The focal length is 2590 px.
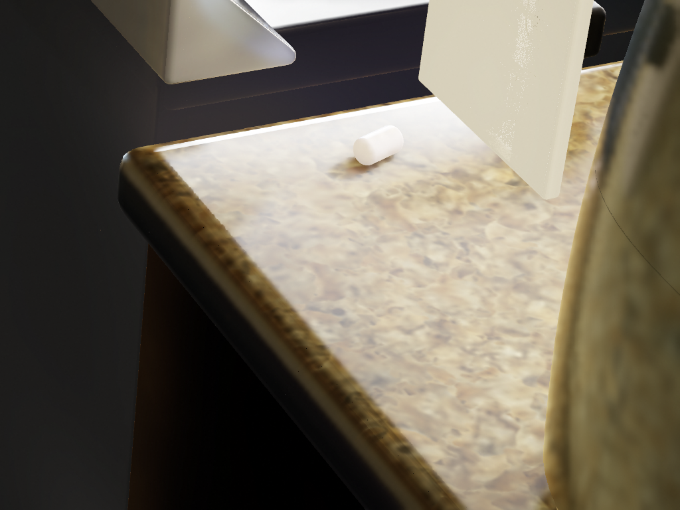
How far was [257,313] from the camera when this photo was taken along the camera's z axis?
49.50 inches

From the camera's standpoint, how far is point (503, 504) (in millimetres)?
1146

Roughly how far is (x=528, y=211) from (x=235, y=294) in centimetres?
17.7

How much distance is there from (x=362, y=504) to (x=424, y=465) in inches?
1.64

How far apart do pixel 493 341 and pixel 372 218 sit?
0.118 meters

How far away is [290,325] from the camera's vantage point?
4.088ft

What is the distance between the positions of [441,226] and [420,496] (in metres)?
0.225

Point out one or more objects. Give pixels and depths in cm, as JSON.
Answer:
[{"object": "white cylinder", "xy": [382, 142], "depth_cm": 137.4}]

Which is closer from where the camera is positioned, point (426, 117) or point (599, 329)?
point (599, 329)

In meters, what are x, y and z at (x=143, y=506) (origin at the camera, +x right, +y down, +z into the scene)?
(-0.113, 0.144, 1.482)

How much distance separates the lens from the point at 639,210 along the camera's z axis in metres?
1.005

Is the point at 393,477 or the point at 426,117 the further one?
the point at 426,117

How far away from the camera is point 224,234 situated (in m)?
1.307

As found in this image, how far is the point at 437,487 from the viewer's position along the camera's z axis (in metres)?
1.151

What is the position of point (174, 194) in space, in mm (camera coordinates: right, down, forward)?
(-85, -31, 1335)

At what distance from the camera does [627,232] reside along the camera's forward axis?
1.015 m

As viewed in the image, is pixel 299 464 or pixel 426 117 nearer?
pixel 299 464

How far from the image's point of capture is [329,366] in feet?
4.004
